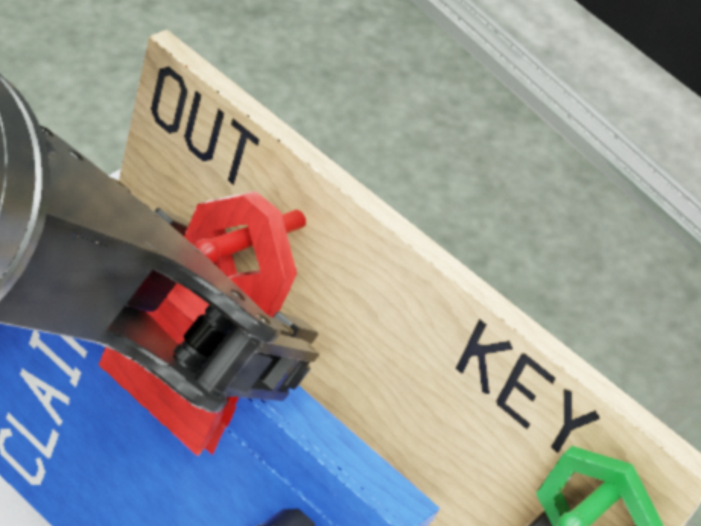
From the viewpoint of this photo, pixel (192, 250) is 35.4 cm away.
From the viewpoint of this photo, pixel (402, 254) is 39.7 cm away.
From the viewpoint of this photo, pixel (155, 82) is 43.8 cm away.
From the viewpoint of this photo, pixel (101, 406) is 44.2 cm away.
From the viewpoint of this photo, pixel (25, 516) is 53.5 cm away.
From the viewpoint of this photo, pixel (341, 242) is 41.2 cm away.
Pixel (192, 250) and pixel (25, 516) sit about 22.4 cm from each other.
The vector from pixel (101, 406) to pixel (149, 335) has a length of 10.6 cm.
